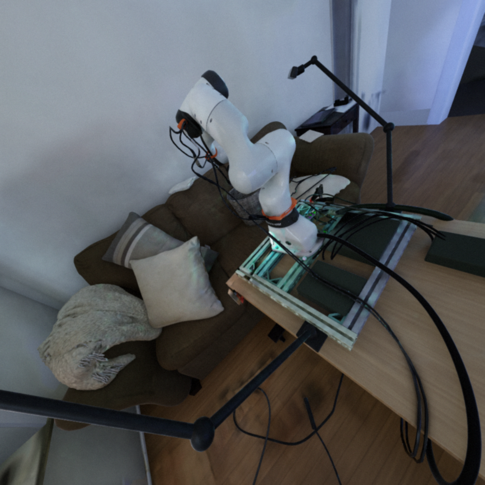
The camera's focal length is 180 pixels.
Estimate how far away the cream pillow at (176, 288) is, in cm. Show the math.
Real size ~ 39.9 cm
Edges: (163, 252), (188, 320)
Size in the image = sqrt((188 - 163)**2 + (320 - 252)**2) = 72 px
Depth = focal length * real size / size in the image = 180 * 39.9 / 72 = 99.8 cm
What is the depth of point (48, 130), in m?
0.992
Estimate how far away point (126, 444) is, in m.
1.030
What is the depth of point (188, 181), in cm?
137.8
